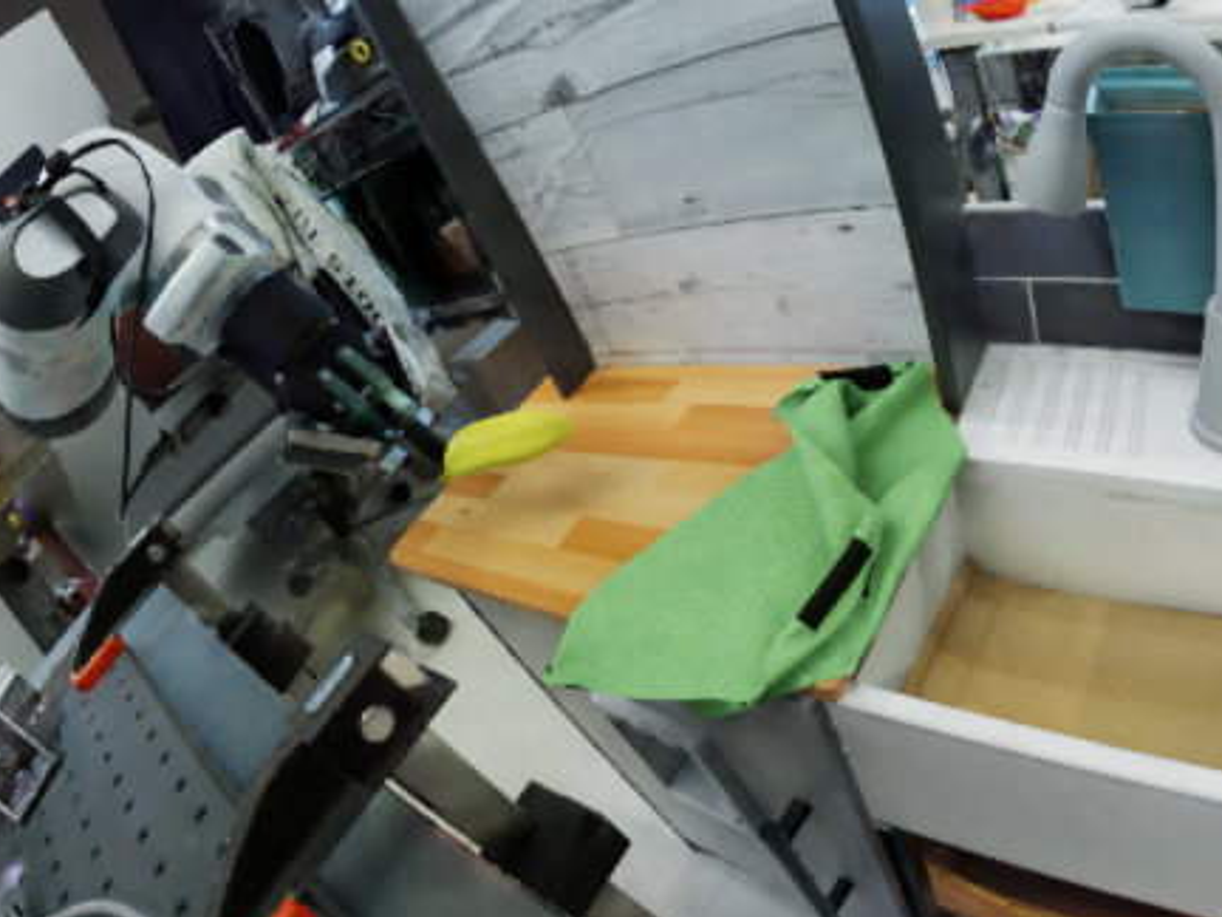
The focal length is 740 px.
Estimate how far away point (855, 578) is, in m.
0.34
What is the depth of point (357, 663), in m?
0.17
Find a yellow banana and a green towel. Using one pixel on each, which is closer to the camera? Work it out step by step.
Yellow banana: pixel (524, 445), depth ≈ 46.0 cm
Green towel: pixel (889, 454), depth ≈ 41.1 cm
Depths: 41.1 < 46.0
Answer: green towel
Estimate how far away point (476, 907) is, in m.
0.16
